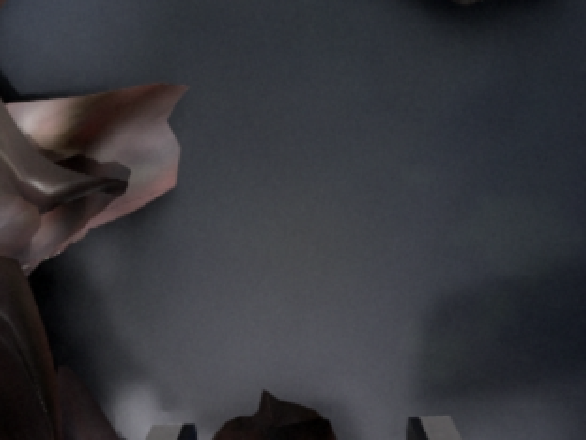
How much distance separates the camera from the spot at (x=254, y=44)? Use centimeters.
around 19.2 cm
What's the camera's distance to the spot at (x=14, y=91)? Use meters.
around 0.193 m
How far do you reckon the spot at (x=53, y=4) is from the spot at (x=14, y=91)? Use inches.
around 0.8 in
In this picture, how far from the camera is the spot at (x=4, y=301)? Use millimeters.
around 181 mm
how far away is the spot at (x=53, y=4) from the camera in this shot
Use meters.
around 0.193 m
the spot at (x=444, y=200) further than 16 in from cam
no
